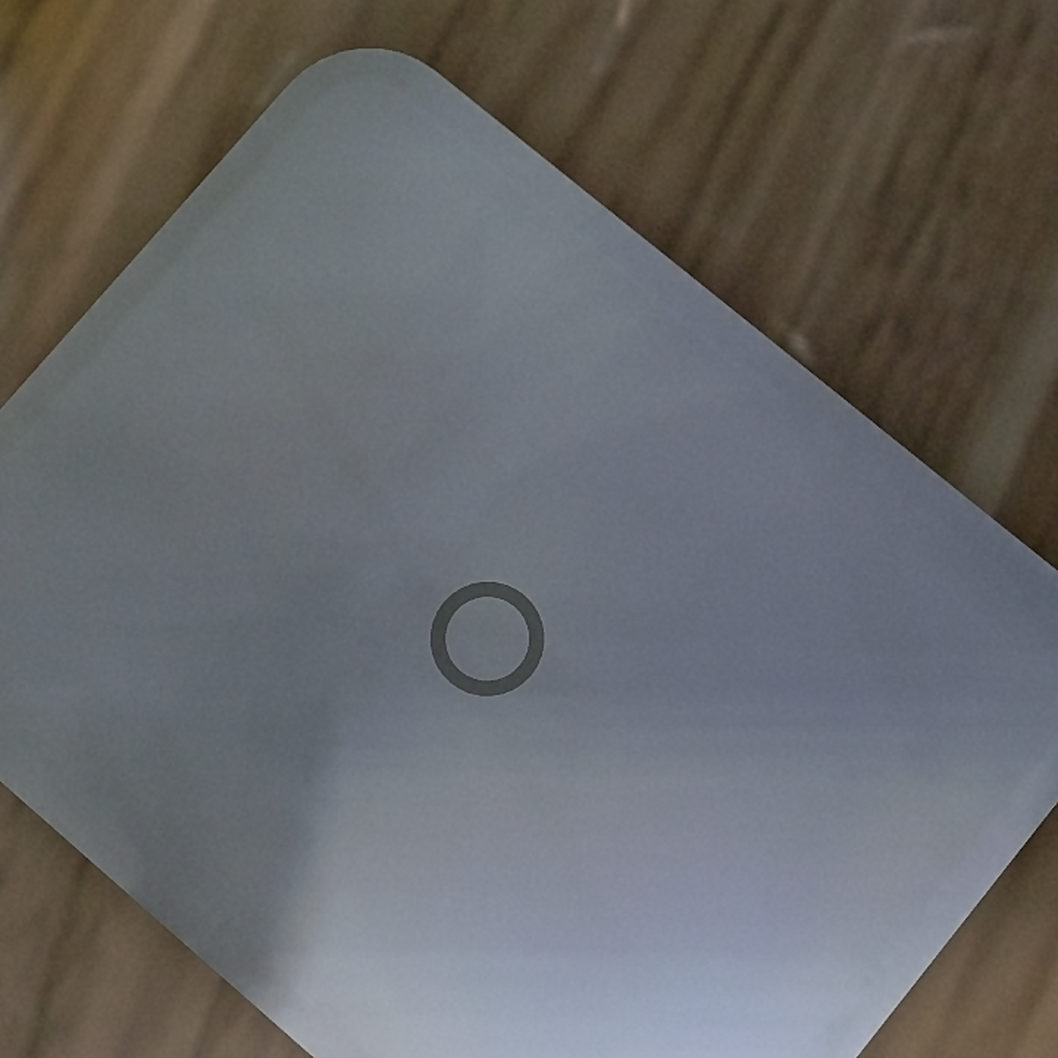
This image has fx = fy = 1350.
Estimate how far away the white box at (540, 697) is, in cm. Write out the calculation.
True span ~ 9.7 cm
Endpoints: (76, 324), (907, 992)
Span in pixels = sqrt((907 - 76)**2 + (992 - 324)**2) = 1066 px
Distance from the camera = focal length * true span / span in pixels = 1350 * 9.7 / 1066 = 12.3 cm
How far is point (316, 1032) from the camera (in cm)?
12.0
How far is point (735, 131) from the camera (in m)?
0.16
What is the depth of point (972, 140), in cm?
15.7
